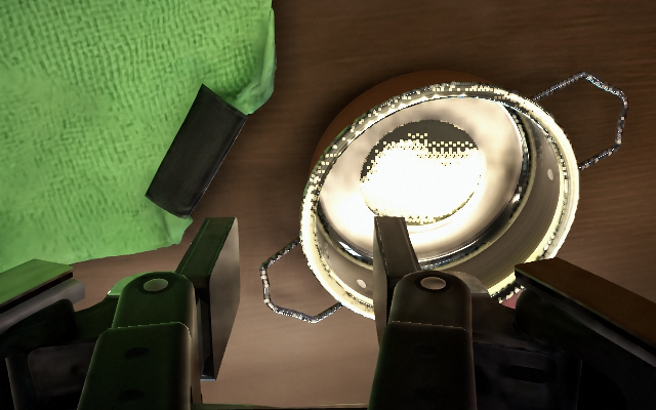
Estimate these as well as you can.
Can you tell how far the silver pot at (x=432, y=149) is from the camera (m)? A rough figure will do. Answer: 0.25 meters from the camera.
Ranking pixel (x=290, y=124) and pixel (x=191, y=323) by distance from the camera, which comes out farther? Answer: The more distant is pixel (x=290, y=124).
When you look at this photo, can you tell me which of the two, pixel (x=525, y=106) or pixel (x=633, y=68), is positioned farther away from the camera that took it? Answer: Probably pixel (x=633, y=68).
